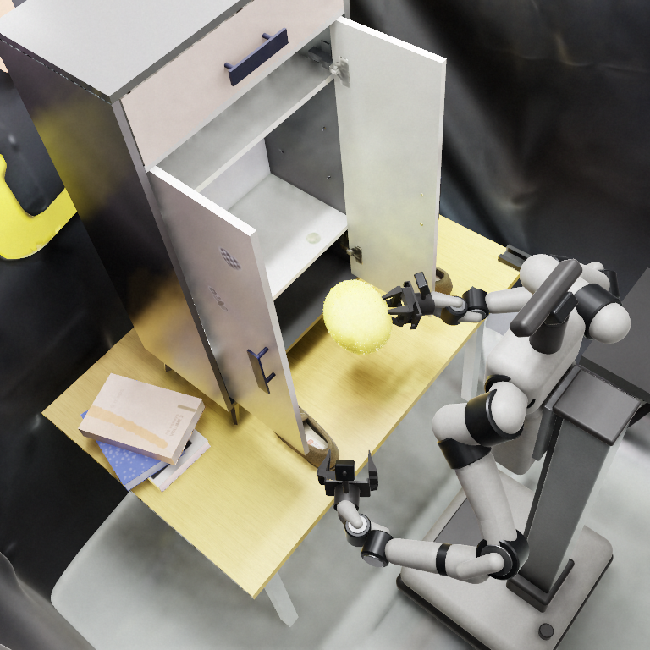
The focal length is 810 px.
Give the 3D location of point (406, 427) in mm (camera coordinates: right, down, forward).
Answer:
(293, 368, 2886)

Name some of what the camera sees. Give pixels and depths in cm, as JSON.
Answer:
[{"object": "cream book", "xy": [137, 409], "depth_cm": 204.3}, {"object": "yellow fuzzy ball", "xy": [365, 323], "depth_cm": 182.9}, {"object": "blue book", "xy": [138, 471], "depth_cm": 198.8}, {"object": "white book", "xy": [192, 444], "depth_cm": 205.6}]

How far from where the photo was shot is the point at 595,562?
236.4 cm

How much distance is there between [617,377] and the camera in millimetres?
2412

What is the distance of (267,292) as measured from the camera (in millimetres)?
1379

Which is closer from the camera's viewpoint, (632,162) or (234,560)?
(234,560)

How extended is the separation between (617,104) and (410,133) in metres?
1.080

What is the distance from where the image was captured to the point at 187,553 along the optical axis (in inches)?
106.35

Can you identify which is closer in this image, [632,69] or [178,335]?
[178,335]

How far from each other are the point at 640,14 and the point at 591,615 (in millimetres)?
1737

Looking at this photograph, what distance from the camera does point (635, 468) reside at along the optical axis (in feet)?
8.905

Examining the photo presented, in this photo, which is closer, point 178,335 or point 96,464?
point 178,335

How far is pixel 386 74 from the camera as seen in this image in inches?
61.46

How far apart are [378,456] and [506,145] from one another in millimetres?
1136

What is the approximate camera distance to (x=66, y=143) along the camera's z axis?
1.465 meters

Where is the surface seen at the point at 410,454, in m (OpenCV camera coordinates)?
(0.301, 0.456, 2.824)

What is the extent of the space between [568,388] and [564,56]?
1.209 m

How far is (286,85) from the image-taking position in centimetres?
168.0
